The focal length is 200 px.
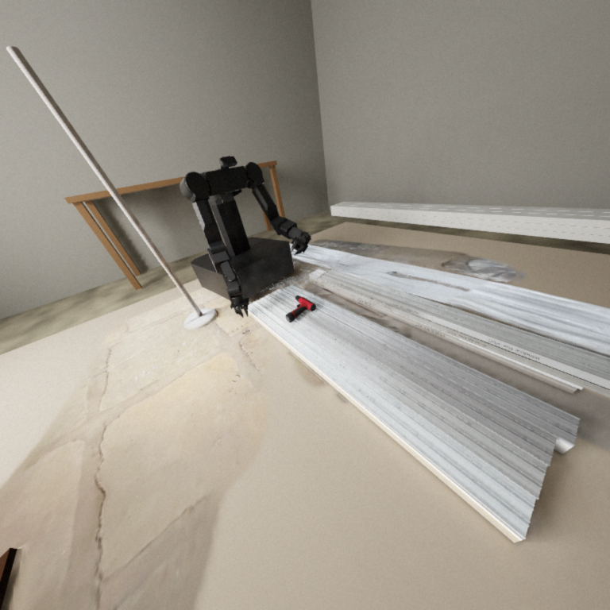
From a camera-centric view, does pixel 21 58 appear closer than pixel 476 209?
Yes

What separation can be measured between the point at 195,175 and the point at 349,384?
127.3 cm

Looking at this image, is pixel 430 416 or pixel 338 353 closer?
pixel 430 416

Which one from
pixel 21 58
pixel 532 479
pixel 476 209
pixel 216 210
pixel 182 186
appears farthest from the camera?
pixel 476 209

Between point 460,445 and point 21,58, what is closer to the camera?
point 460,445

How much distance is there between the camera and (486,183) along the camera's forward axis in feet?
6.098

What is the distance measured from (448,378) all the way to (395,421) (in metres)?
0.250

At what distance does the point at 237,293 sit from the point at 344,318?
58.4 cm

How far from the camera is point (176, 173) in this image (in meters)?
2.235

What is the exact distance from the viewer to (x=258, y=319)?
1188 mm

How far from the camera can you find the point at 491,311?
983 millimetres

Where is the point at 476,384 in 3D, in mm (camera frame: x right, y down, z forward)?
(560, 260, 666)

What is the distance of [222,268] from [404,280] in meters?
1.123

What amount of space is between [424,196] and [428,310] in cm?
204.9

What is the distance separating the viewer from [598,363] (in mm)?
595

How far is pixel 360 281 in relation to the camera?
118.9 centimetres

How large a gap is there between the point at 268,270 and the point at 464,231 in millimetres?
1794

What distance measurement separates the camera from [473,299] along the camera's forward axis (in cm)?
106.5

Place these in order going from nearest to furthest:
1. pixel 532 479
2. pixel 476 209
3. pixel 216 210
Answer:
pixel 532 479
pixel 216 210
pixel 476 209

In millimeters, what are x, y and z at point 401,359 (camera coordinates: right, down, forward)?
(372, 210, 789)

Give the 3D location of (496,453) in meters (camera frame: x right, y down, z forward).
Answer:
(0.486, 0.377, 0.520)

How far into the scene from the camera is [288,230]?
4.734ft

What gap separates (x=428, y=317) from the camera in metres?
0.879
